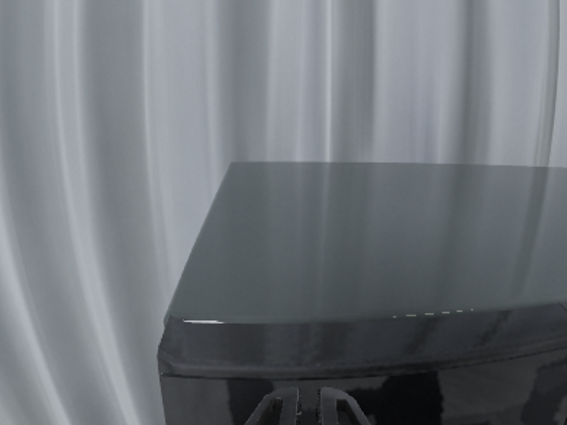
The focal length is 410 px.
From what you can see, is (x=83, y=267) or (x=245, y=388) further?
(x=83, y=267)

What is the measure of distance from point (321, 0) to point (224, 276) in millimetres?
511

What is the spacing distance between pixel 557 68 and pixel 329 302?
0.786m

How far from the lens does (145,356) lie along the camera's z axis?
0.753 metres

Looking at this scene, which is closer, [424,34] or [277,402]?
[277,402]

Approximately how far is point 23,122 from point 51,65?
0.364ft

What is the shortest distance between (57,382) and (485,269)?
863 millimetres

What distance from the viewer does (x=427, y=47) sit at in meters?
0.577

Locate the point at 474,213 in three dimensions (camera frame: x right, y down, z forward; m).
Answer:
(0.171, 0.002, 0.341)

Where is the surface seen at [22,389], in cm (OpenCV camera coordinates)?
(-64.4, 44.1, 81.1)

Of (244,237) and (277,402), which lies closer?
(277,402)

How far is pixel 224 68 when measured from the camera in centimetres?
59.3

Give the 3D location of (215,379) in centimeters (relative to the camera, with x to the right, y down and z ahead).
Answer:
(-2.8, 6.9, 15.9)

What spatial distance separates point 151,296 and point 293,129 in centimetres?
40.8

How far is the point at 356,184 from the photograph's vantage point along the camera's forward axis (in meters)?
0.427

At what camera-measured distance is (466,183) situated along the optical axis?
440 mm

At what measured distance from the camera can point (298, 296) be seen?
217mm

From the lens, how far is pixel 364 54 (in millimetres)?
657

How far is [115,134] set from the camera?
61.9 centimetres

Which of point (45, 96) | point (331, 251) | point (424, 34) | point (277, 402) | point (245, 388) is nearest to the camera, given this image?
point (277, 402)

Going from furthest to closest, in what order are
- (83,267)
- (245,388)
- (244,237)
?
(83,267)
(244,237)
(245,388)

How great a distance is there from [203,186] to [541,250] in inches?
20.64

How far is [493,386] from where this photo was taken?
0.165 m
